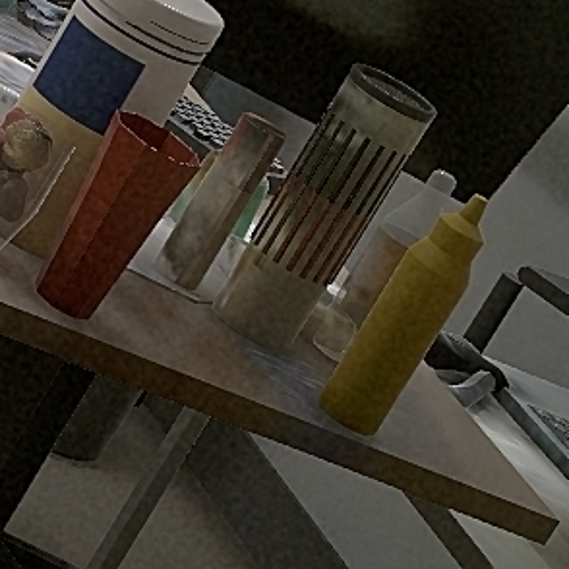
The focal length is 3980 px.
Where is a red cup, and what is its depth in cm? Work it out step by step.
Pixel: (140, 157)
Opposite edges: (69, 316), (163, 127)
Apparent span = √((163 - 69)² + (316 - 127)²) = 211 px
Real span ≈ 16.3 cm
Distance from the camera = focal length × real span / apparent span = 3980 × 16.3 / 211 = 307.5 cm
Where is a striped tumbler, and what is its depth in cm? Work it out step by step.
Pixel: (328, 200)
Opposite edges: (244, 337), (400, 81)
Apparent span = √((400 - 244)² + (337 - 81)²) = 300 px
Real span ≈ 24.5 cm
Distance from the camera = focal length × real span / apparent span = 3980 × 24.5 / 300 = 325.0 cm
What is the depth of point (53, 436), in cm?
451.4
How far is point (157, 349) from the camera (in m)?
3.089
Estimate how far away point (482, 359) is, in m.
3.773
